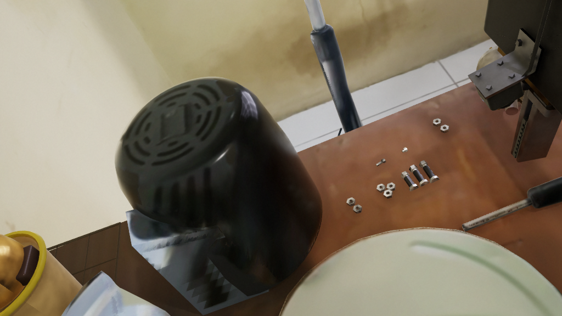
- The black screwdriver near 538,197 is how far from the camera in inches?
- 15 inches
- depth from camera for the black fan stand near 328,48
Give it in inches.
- 35 inches
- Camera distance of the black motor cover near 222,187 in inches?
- 14 inches
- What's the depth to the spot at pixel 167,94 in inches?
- 17 inches
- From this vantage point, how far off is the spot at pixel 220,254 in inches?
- 15 inches
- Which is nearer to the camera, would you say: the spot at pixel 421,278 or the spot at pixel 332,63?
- the spot at pixel 421,278
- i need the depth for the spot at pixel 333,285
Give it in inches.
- 16 inches
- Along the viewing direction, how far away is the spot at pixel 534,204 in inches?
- 16 inches
